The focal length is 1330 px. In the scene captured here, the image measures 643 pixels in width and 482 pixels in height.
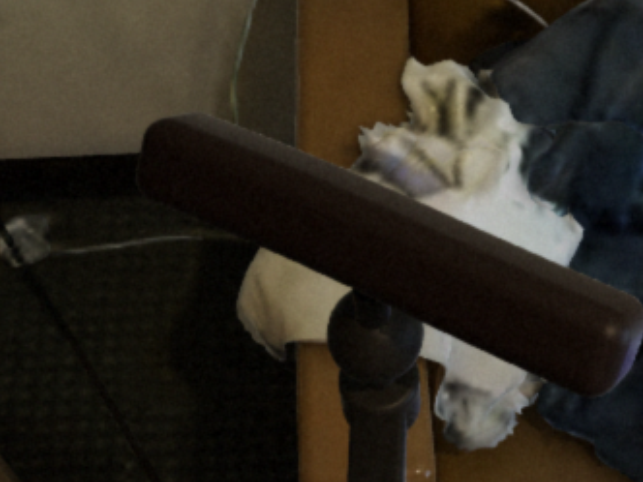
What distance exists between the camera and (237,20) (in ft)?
5.526

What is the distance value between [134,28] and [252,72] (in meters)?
0.162

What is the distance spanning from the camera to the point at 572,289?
0.392m

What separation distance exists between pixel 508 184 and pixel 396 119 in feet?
0.407

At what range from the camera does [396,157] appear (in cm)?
114.3

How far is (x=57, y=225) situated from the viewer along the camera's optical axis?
1.986m

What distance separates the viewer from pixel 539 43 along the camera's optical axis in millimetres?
1220

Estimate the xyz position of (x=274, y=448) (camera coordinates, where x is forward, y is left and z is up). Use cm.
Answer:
(177.2, 6.3, -27.4)

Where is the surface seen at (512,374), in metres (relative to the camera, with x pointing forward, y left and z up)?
(1.136, -0.164, -0.115)

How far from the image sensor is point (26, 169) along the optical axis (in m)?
1.945

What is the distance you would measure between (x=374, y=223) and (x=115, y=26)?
1336 mm

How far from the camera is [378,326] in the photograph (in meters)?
0.444

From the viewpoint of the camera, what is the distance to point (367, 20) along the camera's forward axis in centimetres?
125.4

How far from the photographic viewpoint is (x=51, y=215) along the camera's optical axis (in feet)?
6.548

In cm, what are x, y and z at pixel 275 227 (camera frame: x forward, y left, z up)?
(42.7, 1.4, 0.4)
